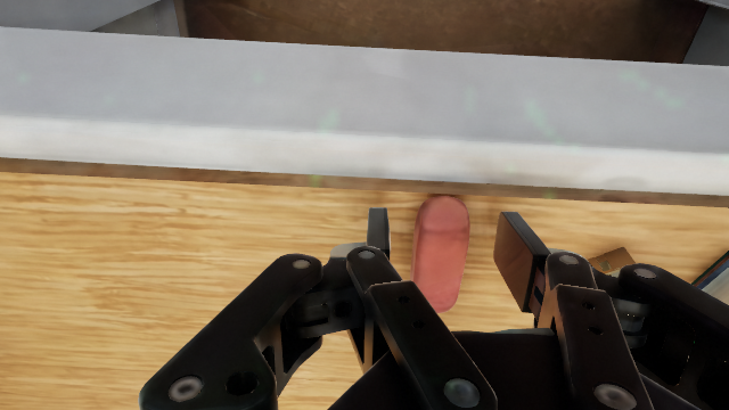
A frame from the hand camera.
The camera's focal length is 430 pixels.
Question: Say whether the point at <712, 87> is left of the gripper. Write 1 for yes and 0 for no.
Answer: 0

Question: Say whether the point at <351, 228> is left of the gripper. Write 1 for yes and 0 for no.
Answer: 1

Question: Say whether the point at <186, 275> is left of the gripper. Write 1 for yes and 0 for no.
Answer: 1

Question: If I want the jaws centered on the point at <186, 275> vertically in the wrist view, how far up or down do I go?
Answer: Down 3.5 centimeters

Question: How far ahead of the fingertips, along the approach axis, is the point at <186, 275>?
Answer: 2.3 centimeters

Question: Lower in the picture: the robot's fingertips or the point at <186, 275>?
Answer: The point at <186, 275>

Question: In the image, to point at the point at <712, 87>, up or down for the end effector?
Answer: Up

